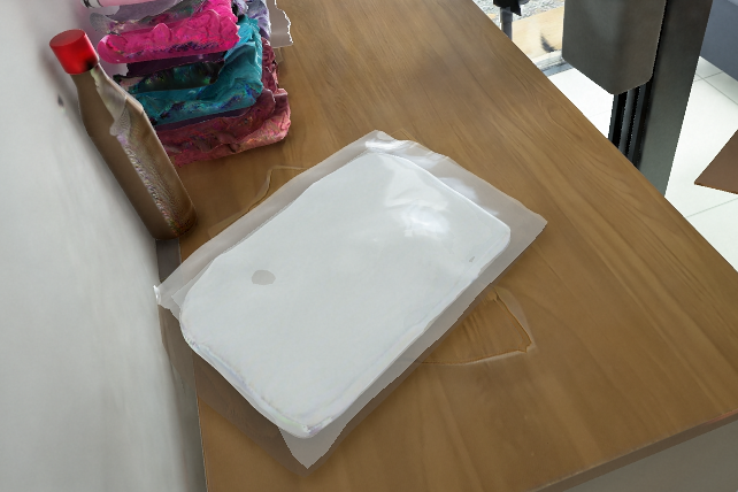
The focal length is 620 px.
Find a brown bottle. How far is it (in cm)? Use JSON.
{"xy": [97, 105], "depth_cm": 55.5}
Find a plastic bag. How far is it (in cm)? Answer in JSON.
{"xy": [482, 213], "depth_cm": 61.6}
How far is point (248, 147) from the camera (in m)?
0.764
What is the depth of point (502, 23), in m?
2.062
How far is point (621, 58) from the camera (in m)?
1.044
